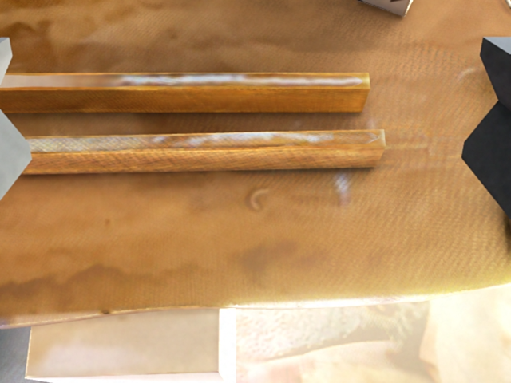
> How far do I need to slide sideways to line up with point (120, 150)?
The left-right offset of point (120, 150) with respect to the end effector is 10.6 centimetres to the left.
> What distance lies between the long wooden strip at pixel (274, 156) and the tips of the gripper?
Measured at the fingertips, my distance to the long wooden strip at pixel (274, 156) is 40.5 centimetres.
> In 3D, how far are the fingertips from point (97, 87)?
Point (97, 87) lies roughly 44.1 centimetres from the fingertips.
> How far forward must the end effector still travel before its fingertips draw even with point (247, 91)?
The approach-axis offset between the TCP and point (247, 91) is 40.1 centimetres.
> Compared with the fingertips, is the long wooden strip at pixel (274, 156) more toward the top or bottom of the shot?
The long wooden strip at pixel (274, 156) is closer to the bottom edge than the fingertips.
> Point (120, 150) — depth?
The estimated depth of point (120, 150) from the camera is 49.9 centimetres.
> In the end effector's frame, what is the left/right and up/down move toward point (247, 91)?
Lining up the fingers on point (247, 91) means moving them 0.1 centimetres to the right and 13.2 centimetres down.
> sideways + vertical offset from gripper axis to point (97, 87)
The in-plane displacement from the gripper axis to point (97, 87) amounts to 13.1 centimetres to the left and 12.7 centimetres down.
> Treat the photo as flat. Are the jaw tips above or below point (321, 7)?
The jaw tips appear below point (321, 7) in the photo.
